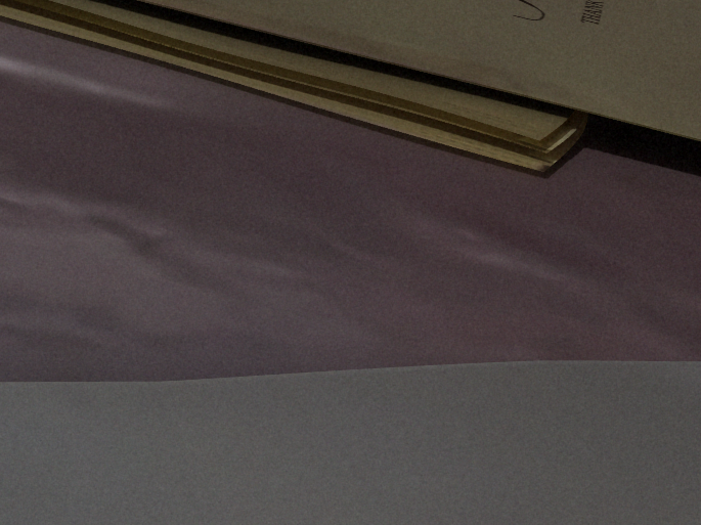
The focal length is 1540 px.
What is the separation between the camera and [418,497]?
32.1 cm

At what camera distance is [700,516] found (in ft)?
1.075

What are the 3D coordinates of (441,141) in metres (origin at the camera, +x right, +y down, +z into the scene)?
(0.030, -0.040, 0.506)

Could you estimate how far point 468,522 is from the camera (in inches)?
12.44

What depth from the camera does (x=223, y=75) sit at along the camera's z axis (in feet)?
1.723

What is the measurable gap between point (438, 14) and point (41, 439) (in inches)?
12.22

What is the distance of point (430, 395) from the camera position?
0.356 m

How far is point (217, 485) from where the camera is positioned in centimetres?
31.7

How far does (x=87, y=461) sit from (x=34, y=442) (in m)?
0.012

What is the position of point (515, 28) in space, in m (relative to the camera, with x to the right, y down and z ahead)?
(0.063, -0.090, 0.589)

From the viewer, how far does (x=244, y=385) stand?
0.350 metres

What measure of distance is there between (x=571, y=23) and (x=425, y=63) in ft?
0.334

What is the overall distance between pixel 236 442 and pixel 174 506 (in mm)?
26

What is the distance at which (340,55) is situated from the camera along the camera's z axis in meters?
0.542

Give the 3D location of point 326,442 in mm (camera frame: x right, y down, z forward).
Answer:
(-5, 39, 335)

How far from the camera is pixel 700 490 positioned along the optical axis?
0.336 meters
